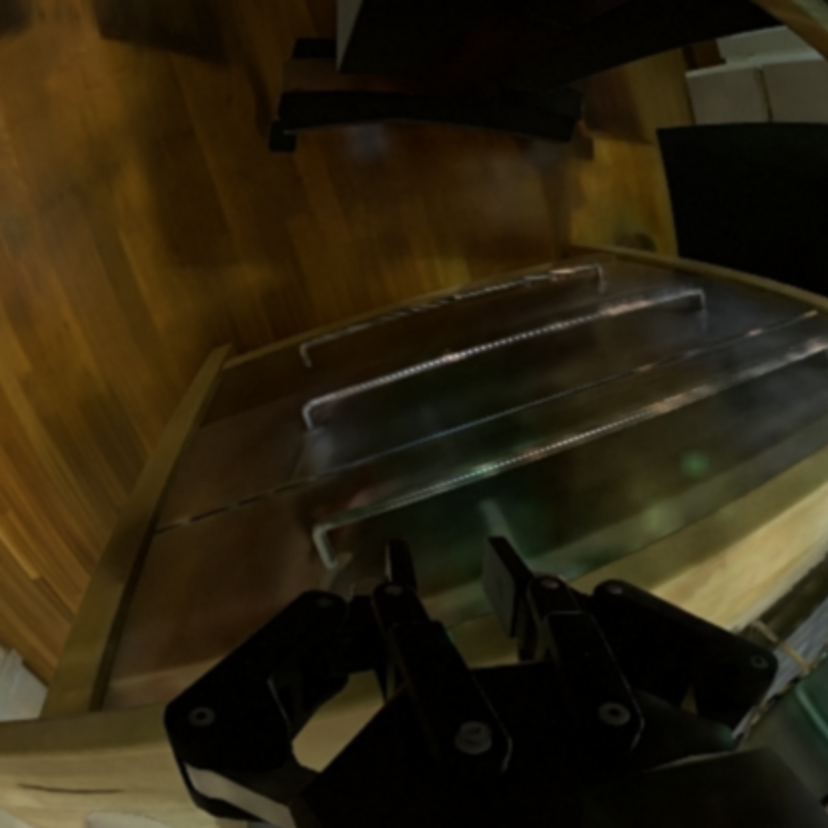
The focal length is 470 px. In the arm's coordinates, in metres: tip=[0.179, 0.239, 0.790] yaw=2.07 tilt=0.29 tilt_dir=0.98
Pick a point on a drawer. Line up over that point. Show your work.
Drawer: pixel (422, 385)
Where the gripper would land: (318, 281)
Error right in the picture ≈ 0.077 m
Error up in the picture ≈ -0.047 m
Picture right, in the arm's axes = (cos(yaw), sin(yaw)) = (cos(2.07), sin(2.07)) = (-0.479, 0.878)
Picture up, in the arm's axes = (-sin(yaw), cos(yaw)) = (-0.878, -0.479)
Move = error right * picture right + error up * picture up = 0.077 * (-0.479, 0.878) + (-0.047) * (-0.878, -0.479) = (0.004, 0.090) m
Target = tip + move = (0.179, 0.239) + (0.004, 0.090) = (0.183, 0.329) m
Distance to move = sqrt(0.004^2 + 0.090^2) = 0.090 m
Lined up before the move (within 0.02 m)? 0.090 >= 0.02, so no
